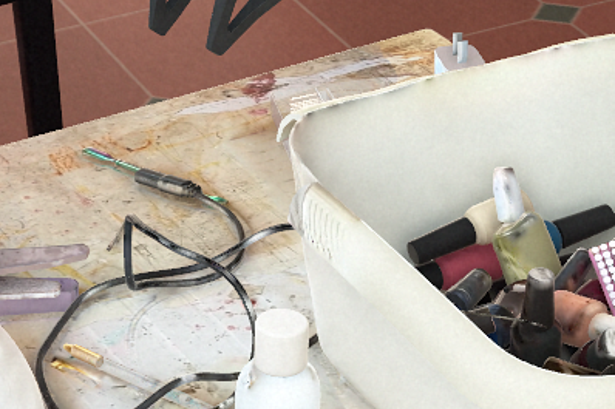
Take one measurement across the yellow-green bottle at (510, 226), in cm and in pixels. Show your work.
Physical size ≈ 2.9 cm
Edge pixels: (493, 233), (540, 216)
Size in pixels = sqrt((540 - 493)^2 + (233 - 216)^2) = 50 px
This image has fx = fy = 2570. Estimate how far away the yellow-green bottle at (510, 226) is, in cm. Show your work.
Distance from the camera = focal length * physical size / size in pixels = 2570 * 2.9 / 50 = 149.1 cm
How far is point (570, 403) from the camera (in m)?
1.198
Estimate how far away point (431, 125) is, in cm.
148.0
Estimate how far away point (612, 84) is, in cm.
150.9
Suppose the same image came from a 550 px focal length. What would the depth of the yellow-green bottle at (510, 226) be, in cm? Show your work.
Distance from the camera = focal length * physical size / size in pixels = 550 * 2.9 / 50 = 31.9 cm
